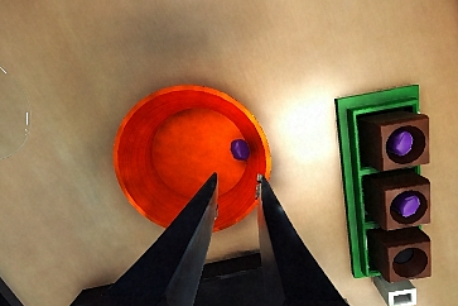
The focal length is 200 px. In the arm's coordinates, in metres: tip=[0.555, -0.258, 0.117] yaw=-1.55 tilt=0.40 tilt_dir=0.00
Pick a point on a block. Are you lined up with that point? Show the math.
Block: at (370, 128)
Going straight down, the gripper lands at: (241, 159)
Error right in the image: about 0.079 m
Error up in the image: about 0.027 m
Image right, in the arm's axes = (cos(yaw), sin(yaw)) = (cos(-1.55), sin(-1.55)) = (0.021, -1.000)
Image up, in the arm's axes = (-sin(yaw), cos(yaw)) = (1.000, 0.021)
Move = error right * image right + error up * image up = 0.079 * (0.021, -1.000) + 0.027 * (1.000, 0.021) = (0.029, -0.078) m
Target = tip + move = (0.555, -0.258) + (0.029, -0.078) = (0.584, -0.336) m
Length of the move = sqrt(0.029^2 + (-0.078)^2) = 0.083 m
Lined up (within 0.02 m)? 0.083 >= 0.02, so no
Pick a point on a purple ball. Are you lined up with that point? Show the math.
Purple ball: at (396, 143)
Going straight down, the gripper lands at: (241, 159)
Error right in the image: about 0.089 m
Error up in the image: about 0.021 m
Image right, in the arm's axes = (cos(yaw), sin(yaw)) = (cos(-1.55), sin(-1.55)) = (0.021, -1.000)
Image up, in the arm's axes = (-sin(yaw), cos(yaw)) = (1.000, 0.021)
Move = error right * image right + error up * image up = 0.089 * (0.021, -1.000) + 0.021 * (1.000, 0.021) = (0.023, -0.089) m
Target = tip + move = (0.555, -0.258) + (0.023, -0.089) = (0.578, -0.347) m
Length of the move = sqrt(0.023^2 + (-0.089)^2) = 0.092 m
Lined up (within 0.02 m)? 0.092 >= 0.02, so no
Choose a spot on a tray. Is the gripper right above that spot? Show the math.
Tray: at (377, 106)
Going straight down, the gripper lands at: (241, 159)
Error right in the image: about 0.086 m
Error up in the image: about 0.040 m
Image right, in the arm's axes = (cos(yaw), sin(yaw)) = (cos(-1.55), sin(-1.55)) = (0.021, -1.000)
Image up, in the arm's axes = (-sin(yaw), cos(yaw)) = (1.000, 0.021)
Move = error right * image right + error up * image up = 0.086 * (0.021, -1.000) + 0.040 * (1.000, 0.021) = (0.042, -0.085) m
Target = tip + move = (0.555, -0.258) + (0.042, -0.085) = (0.597, -0.343) m
Length of the move = sqrt(0.042^2 + (-0.085)^2) = 0.095 m
Lined up (within 0.02 m)? 0.095 >= 0.02, so no
